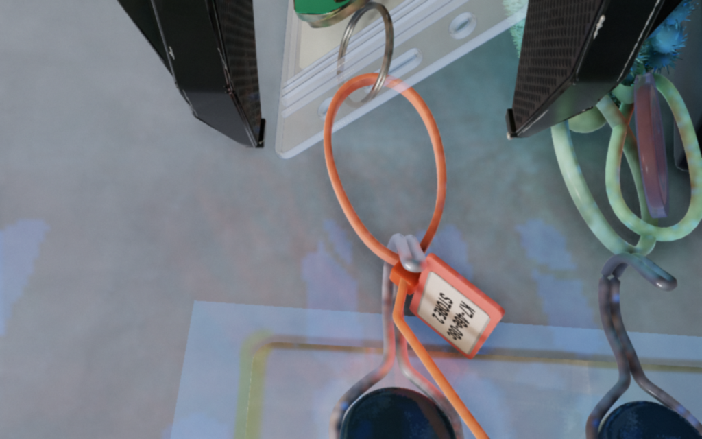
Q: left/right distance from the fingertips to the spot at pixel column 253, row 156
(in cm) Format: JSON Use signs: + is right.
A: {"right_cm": -2.8}
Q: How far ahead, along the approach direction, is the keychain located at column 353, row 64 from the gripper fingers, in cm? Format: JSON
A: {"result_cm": 1.1}
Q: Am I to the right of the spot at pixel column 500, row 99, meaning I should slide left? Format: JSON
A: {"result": false}
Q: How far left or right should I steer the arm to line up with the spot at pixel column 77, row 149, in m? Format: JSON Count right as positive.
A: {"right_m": -0.066}
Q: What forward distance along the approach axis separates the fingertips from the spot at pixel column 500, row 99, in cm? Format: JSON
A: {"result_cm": 3.7}
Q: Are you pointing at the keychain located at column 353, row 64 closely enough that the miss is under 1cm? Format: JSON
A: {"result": false}
